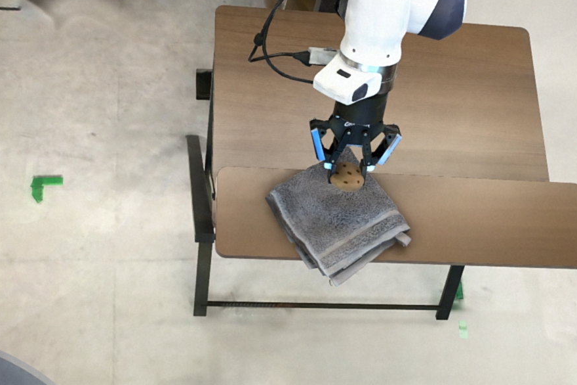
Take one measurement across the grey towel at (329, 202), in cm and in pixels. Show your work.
Actual size: about 18.1 cm
Edge pixels: (309, 166), (366, 264)
Apparent size = sqrt((366 - 309)^2 + (264 - 166)^2) = 113 px
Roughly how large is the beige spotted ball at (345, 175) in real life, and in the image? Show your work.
Actual size: about 4.7 cm
Edge pixels: (335, 171), (363, 184)
Apparent size = sqrt((363 - 335)^2 + (184 - 171)^2) = 31 px
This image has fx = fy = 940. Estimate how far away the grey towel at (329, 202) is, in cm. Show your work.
Distance = focal length * actual size / apparent size = 940 * 18.1 / 113 = 150.6 cm
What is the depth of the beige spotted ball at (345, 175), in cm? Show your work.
Distance = focal length * actual size / apparent size = 940 * 4.7 / 31 = 142.5 cm
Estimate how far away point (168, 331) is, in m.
2.241
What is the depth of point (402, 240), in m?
1.501
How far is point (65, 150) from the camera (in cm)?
237.8
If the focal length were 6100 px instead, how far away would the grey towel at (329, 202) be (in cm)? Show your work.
Distance = focal length * actual size / apparent size = 6100 * 18.1 / 113 = 977.1 cm
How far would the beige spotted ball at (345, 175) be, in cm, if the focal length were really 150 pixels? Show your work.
Distance = focal length * actual size / apparent size = 150 * 4.7 / 31 = 22.7 cm
